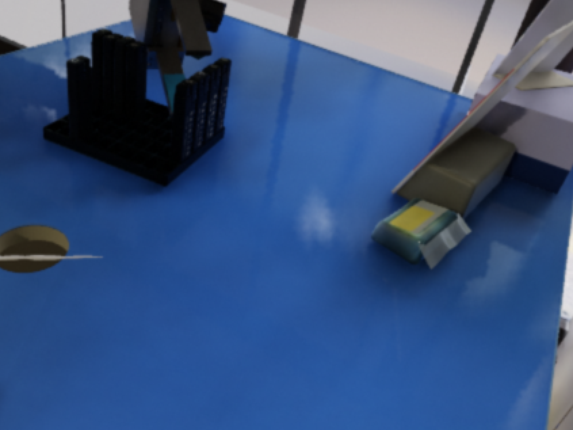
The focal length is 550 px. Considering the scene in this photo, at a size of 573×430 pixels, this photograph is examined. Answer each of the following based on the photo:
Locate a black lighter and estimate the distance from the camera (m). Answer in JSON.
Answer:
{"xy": [109, 56], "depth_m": 0.483}

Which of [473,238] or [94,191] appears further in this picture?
[473,238]

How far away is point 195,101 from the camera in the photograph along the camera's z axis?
0.447 meters

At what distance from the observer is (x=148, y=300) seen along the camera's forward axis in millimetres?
351

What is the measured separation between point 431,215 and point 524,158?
0.178 metres

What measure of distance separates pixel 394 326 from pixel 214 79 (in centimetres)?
25.0

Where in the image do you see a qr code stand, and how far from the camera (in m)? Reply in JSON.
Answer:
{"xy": [447, 179], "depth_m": 0.464}

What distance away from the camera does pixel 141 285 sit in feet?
1.182

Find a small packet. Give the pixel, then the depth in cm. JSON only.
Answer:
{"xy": [412, 232], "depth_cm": 41.7}

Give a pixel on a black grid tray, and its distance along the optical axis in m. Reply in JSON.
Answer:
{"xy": [126, 153], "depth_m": 0.467}

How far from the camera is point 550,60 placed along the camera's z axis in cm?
62.1

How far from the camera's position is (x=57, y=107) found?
20.64 inches

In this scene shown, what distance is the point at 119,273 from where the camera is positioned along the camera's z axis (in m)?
0.365

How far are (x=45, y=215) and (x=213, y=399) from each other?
19.4cm

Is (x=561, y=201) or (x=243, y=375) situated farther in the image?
(x=561, y=201)

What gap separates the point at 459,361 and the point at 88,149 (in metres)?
0.331

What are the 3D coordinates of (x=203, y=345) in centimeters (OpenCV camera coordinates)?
(-5.0, 7.8, 33.1)

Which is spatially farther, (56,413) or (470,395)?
(470,395)

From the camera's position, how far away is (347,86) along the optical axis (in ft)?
2.286

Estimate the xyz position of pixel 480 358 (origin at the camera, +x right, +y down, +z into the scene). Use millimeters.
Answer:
(126, 93, 364)

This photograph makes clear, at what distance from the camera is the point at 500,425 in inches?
12.82
